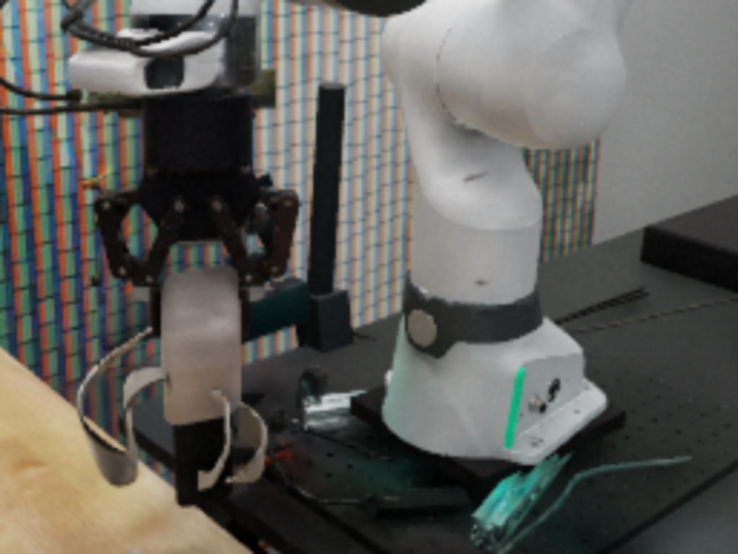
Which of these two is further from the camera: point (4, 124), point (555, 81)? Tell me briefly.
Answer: Probably point (4, 124).
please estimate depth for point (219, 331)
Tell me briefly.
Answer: Somewhere near 2.3 ft.
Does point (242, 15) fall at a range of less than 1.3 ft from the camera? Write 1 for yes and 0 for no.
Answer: 0
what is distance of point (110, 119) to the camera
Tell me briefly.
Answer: Close to 5.3 ft.
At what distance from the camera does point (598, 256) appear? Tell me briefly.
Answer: Maybe 5.2 ft.
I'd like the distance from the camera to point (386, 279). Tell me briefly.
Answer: I'd say 7.2 ft.
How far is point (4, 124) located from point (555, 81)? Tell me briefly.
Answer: The distance is about 3.2 ft.
